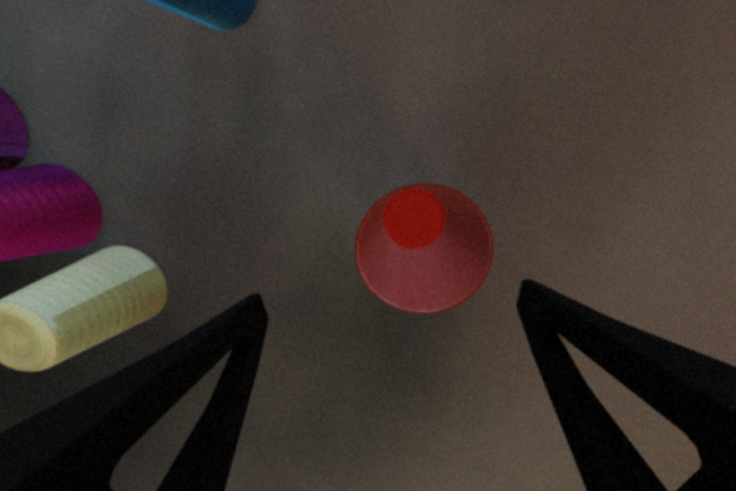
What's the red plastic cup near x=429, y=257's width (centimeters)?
Best guess: 7.6 centimeters.
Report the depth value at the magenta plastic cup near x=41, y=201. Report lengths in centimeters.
It's about 21.3 centimeters away.
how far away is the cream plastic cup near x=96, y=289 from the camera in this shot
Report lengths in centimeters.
It's roughly 21.4 centimeters from the lens.
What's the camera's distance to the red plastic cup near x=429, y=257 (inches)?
Around 8.8 inches.
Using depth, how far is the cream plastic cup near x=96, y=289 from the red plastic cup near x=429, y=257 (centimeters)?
Roughly 25.0 centimeters.
